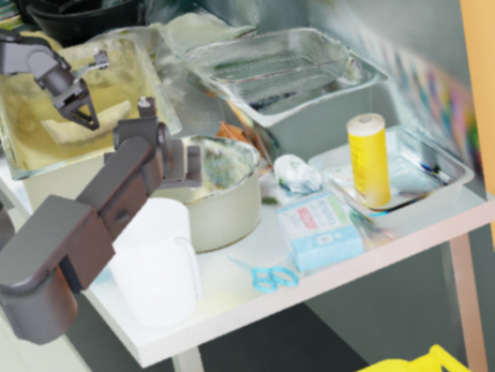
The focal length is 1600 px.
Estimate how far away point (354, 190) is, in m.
2.84
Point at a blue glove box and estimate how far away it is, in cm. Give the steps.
Location: (301, 226)
Edges: (287, 243), (350, 219)
Apparent size = sqrt((350 - 287)**2 + (243 - 219)**2) = 67 px
Real size ~ 11.2 cm
Distance = focal length * real size / apparent size = 1600 * 11.2 / 67 = 267.5 cm
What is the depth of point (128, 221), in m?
2.23
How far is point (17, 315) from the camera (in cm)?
208.6
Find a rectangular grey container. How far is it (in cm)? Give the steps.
Location: (273, 51)
Edges: (187, 80), (349, 50)
Apparent size = sqrt((349 - 187)**2 + (80 - 50)**2) = 165 px
Real size ~ 30.8 cm
Distance = focal length * real size / apparent size = 1600 * 30.8 / 165 = 298.7 cm
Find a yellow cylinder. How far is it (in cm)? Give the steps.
Location: (362, 163)
Edges: (351, 162), (387, 159)
Apparent size = sqrt((387 - 351)**2 + (162 - 159)**2) = 36 px
Real size ~ 6.2 cm
Distance = focal length * real size / apparent size = 1600 * 6.2 / 36 = 275.6 cm
